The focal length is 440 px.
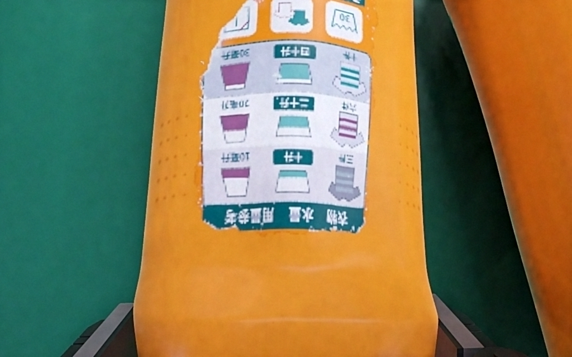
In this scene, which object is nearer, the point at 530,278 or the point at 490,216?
the point at 530,278

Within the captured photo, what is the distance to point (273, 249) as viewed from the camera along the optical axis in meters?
0.106

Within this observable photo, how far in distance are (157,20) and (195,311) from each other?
152 mm

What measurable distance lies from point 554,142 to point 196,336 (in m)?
0.112

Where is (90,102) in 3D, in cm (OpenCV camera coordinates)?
(-8.3, -3.2, 18.8)

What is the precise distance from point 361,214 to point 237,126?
0.130 feet

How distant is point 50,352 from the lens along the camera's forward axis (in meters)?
0.156

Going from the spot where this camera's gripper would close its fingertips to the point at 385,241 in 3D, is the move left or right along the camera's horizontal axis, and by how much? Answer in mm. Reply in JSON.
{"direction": "right", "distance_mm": 28}

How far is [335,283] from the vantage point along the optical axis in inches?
4.05

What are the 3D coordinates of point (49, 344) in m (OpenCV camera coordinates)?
(-0.084, 0.059, 0.157)

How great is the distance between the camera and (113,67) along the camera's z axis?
19.4 centimetres

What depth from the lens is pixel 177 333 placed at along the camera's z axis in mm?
95

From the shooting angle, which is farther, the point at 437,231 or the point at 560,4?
the point at 437,231

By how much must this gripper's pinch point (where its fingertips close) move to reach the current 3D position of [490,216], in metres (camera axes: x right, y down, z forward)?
(0.083, -0.032, 0.027)

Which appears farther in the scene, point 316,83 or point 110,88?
point 110,88

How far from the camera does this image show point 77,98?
0.189 m

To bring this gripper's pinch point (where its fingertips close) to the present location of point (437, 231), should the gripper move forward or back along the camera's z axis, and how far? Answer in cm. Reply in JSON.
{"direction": "forward", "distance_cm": 2.5}

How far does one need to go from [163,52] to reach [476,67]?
0.360 feet

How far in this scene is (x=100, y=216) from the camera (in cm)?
17.2

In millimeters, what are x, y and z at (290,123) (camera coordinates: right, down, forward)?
(1, -14, 113)

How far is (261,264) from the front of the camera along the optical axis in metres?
0.105

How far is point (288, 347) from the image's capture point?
93mm

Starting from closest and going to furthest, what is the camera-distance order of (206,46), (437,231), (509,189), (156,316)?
1. (156,316)
2. (206,46)
3. (509,189)
4. (437,231)

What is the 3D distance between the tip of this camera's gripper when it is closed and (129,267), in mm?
61

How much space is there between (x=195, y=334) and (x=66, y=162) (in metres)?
0.118

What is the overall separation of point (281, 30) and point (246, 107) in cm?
2.3

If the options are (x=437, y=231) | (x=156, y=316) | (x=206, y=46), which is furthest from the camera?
(x=437, y=231)
